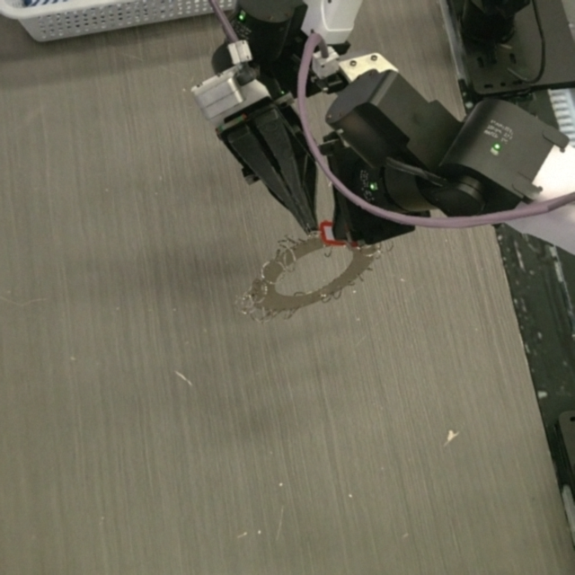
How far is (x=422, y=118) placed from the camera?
107.3cm

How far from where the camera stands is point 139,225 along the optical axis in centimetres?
160.7

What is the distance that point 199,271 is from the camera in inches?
62.23

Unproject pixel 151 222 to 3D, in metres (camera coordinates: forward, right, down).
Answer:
(1.610, -0.156, -0.074)

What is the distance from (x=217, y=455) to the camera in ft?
4.854

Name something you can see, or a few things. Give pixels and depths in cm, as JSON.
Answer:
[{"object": "white plastic basket", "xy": [23, 13], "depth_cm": 161.3}, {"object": "silver keyring", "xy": [272, 300], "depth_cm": 142.3}]

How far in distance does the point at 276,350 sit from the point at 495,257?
27.5cm

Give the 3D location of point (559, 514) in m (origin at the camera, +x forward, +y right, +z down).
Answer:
(1.455, 0.281, 0.234)

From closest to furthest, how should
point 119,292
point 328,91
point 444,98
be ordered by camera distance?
point 328,91 → point 119,292 → point 444,98

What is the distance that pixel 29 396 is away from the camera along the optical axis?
1.508 meters

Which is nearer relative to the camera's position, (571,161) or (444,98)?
(571,161)

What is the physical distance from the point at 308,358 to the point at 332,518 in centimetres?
18.2

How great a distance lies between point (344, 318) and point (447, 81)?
0.347 meters

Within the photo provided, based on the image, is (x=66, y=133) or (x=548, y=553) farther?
(x=66, y=133)

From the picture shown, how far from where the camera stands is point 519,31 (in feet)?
5.643

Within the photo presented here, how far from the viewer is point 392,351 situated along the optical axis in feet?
5.047

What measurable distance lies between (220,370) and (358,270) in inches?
7.73

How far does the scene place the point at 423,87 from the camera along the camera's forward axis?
170.2 cm
